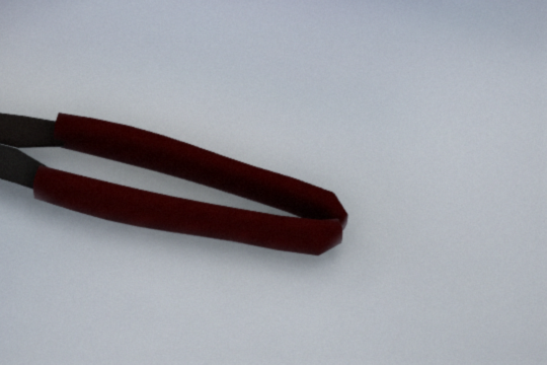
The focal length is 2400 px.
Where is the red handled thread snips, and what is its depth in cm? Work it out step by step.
Location: (112, 207)
Edge pixels: (108, 220), (132, 126)
Size in the image = sqrt((132 - 108)**2 + (220 - 126)**2) = 97 px
Real size ~ 2.3 cm
Depth = focal length * real size / size in the image = 2400 * 2.3 / 97 = 56.9 cm
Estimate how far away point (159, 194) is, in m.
0.55
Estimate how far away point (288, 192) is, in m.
0.55
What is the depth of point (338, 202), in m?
0.55
